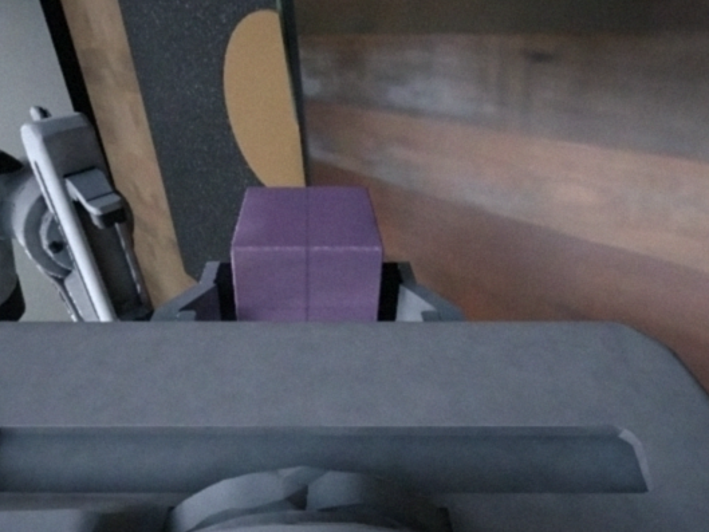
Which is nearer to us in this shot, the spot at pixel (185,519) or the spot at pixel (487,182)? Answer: spot at pixel (185,519)
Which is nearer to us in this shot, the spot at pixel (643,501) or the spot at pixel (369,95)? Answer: spot at pixel (643,501)
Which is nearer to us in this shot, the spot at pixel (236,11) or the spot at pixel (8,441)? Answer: spot at pixel (8,441)
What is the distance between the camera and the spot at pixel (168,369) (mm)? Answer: 121
